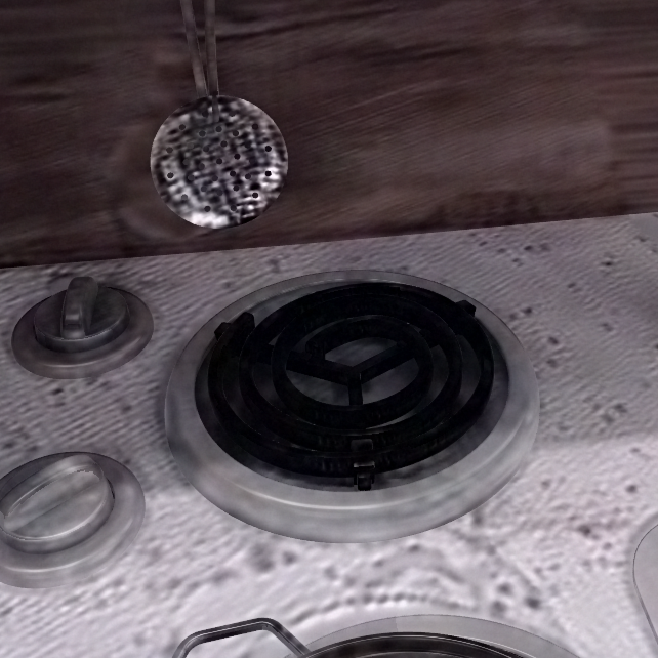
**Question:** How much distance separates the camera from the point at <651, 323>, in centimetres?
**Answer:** 40 centimeters

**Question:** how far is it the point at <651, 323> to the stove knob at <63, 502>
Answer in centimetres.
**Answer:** 23 centimeters

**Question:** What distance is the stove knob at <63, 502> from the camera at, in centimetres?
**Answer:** 33 centimeters

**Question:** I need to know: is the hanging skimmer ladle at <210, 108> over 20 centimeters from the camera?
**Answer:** Yes

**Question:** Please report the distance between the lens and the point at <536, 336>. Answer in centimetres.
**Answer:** 40 centimeters

